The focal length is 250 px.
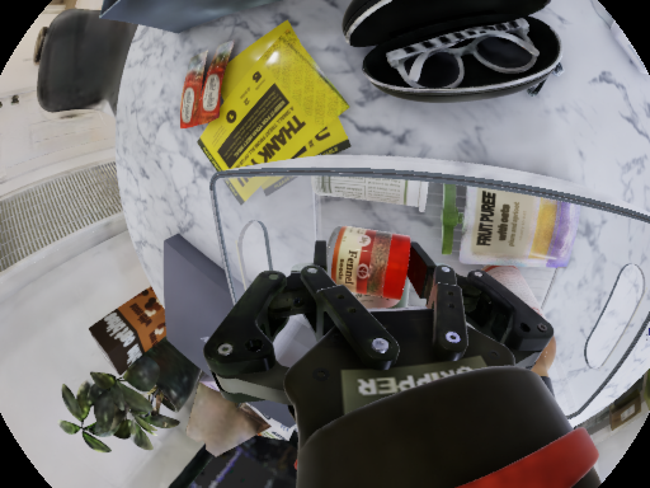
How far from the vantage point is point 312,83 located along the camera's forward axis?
0.188 meters

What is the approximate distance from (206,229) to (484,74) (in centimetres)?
33.8

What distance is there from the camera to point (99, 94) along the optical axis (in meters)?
0.617

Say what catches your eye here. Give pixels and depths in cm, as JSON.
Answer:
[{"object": "red sachet", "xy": [212, 89], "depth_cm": 21.3}, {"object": "plant", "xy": [173, 384], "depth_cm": 46.6}, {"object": "yellow envelope", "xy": [274, 97], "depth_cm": 20.3}, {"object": "glasses", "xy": [441, 69], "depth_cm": 14.0}, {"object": "yellow packet", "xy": [257, 52], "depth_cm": 19.0}]

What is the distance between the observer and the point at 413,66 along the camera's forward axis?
13.9 centimetres

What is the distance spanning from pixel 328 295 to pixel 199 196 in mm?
258

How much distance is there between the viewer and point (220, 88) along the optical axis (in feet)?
0.694

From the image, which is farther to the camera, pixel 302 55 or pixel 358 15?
pixel 302 55

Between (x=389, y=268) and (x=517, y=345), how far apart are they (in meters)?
0.086

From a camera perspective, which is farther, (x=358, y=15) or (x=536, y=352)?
(x=358, y=15)

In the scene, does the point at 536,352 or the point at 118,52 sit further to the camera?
the point at 118,52

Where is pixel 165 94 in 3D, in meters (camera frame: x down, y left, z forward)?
(-0.196, 0.209, 0.244)

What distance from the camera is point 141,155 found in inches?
11.80

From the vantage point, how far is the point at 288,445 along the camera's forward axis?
64.1cm

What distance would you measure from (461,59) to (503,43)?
4.1cm

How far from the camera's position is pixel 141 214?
0.350 metres

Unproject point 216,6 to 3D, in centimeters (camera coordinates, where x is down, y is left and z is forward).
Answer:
(-23.8, 10.9, 15.6)

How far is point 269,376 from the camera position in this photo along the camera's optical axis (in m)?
0.073
